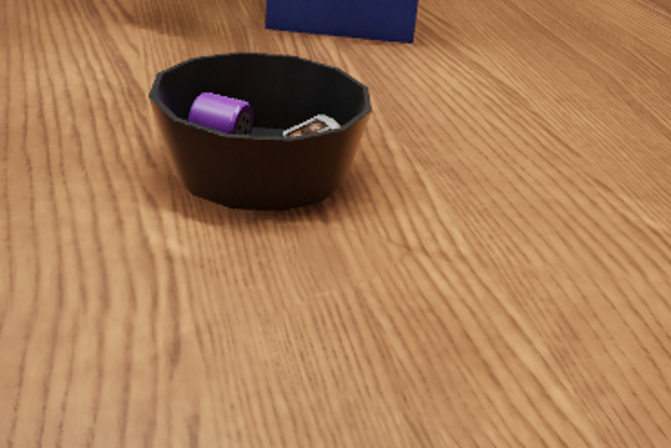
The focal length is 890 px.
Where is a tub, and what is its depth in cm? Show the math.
Position in the image: (318, 171)
Opposite edges: (157, 126), (362, 136)
Size in the image = √((362 - 157)² + (136 - 126)²) = 205 px
Real size ≈ 11.3 cm
Depth = focal length × real size / size in the image = 890 × 11.3 / 205 = 49.1 cm
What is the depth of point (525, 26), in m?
0.83
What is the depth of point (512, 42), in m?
0.79
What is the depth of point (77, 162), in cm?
52.1
